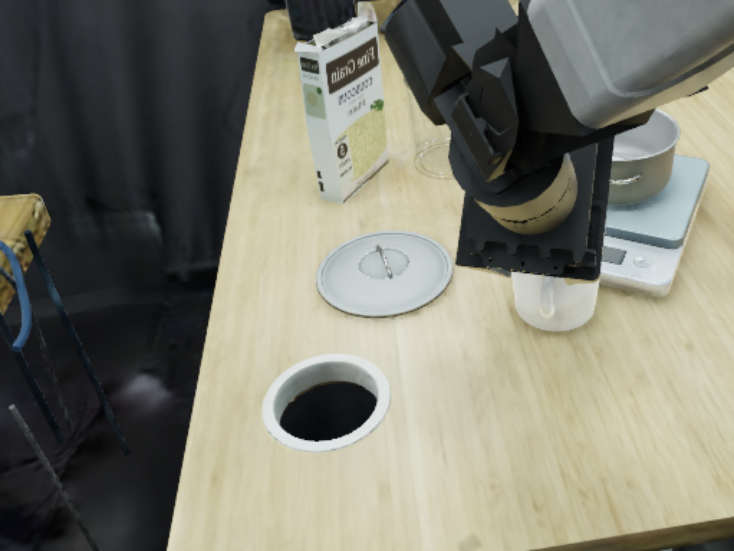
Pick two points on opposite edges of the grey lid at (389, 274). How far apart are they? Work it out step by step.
Real span ≈ 12.0 cm
Endpoints: (316, 274), (452, 274)
Apparent span = 452 - 316 = 136 px
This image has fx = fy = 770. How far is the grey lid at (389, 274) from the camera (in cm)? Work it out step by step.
Depth = focal length × real span / apparent span = 770 × 12.0 / 136 = 67.9 cm
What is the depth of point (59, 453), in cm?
153.3
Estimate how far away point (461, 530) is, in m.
0.472
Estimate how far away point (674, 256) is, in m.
0.660
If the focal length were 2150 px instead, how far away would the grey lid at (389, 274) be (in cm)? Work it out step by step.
Depth = focal length × real span / apparent span = 2150 × 12.0 / 136 = 189.7 cm
